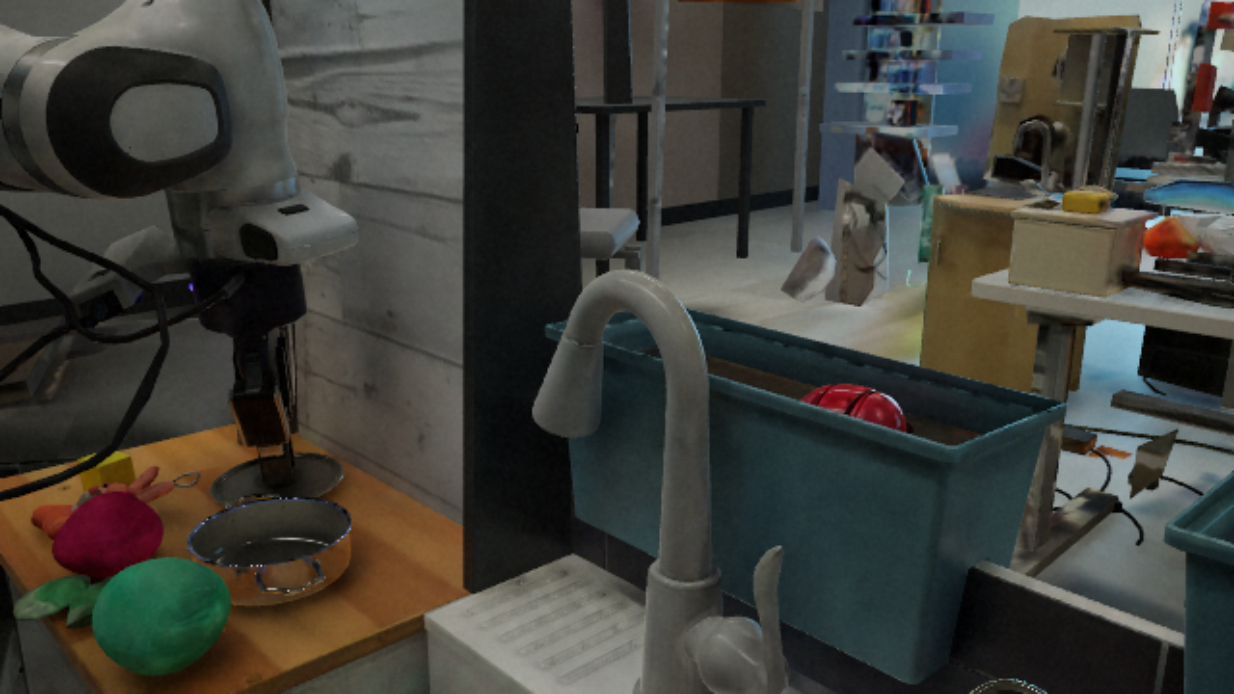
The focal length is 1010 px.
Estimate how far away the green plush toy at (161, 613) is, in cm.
52.6
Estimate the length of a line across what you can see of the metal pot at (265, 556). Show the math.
True size ≈ 9.6 cm
Edge pixels: (187, 549), (350, 549)
Apparent size = 350 - 187 = 163 px
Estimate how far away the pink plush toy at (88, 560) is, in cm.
58.4
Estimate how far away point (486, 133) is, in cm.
56.7
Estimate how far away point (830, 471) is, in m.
0.455
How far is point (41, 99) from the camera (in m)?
0.563
